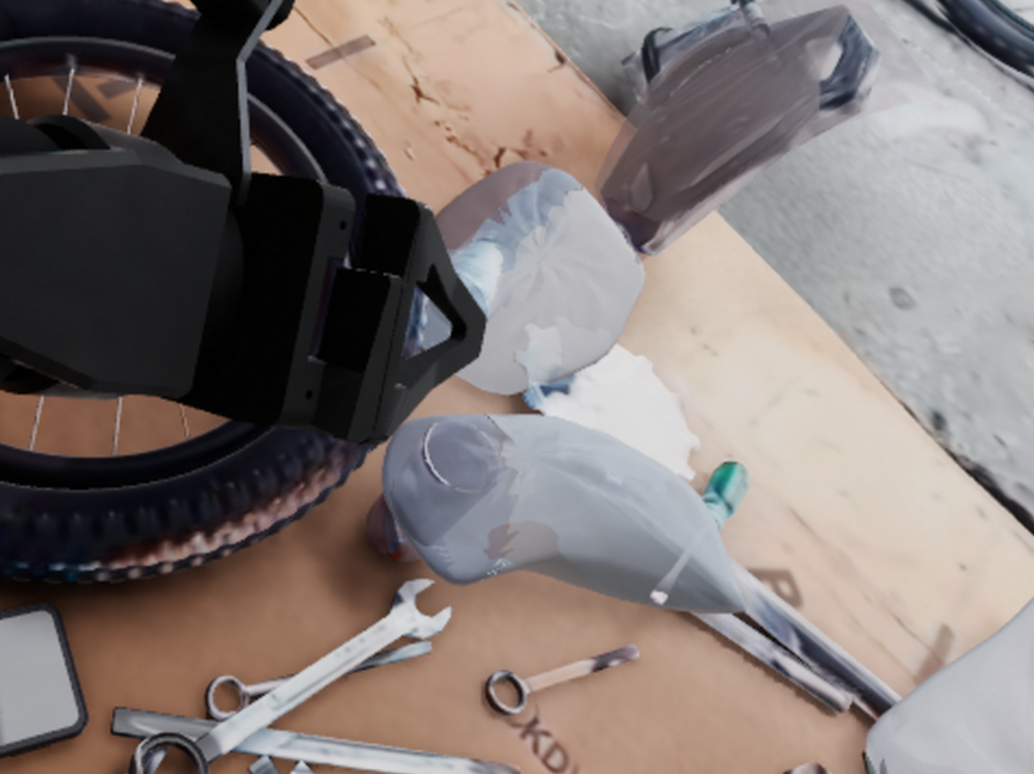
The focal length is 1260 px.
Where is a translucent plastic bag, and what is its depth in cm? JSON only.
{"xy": [486, 482], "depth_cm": 74.9}
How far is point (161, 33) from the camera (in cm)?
88.9
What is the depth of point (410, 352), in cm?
80.2
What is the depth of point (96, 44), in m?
0.878
